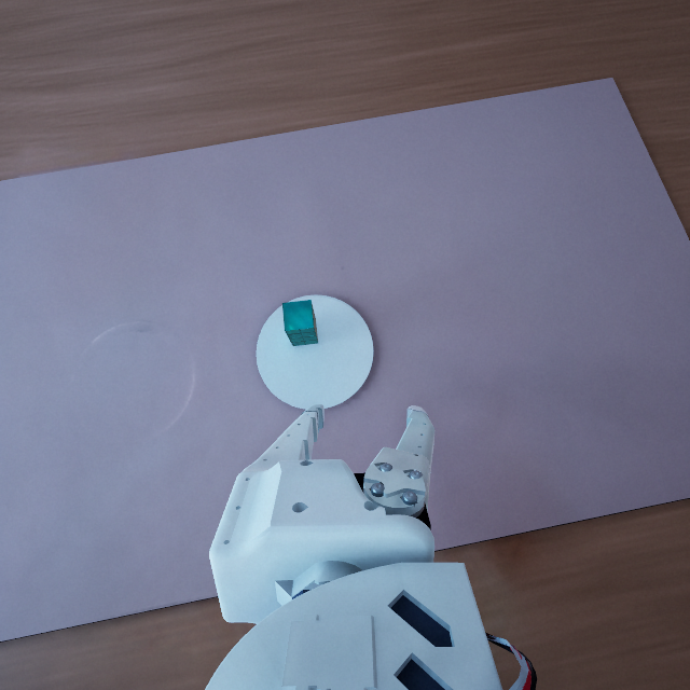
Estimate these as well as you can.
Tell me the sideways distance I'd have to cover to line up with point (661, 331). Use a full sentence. The lateral move that lines the hand up with point (661, 331) is 24.5 cm right.
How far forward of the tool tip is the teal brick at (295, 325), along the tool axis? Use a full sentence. Along the gripper's pointing direction, the teal brick at (295, 325) lies ahead of the fingertips by 5.8 cm.
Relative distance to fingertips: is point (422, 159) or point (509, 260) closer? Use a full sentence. If you compare point (422, 159) and point (509, 260), the one nearest the gripper jaws is point (509, 260).
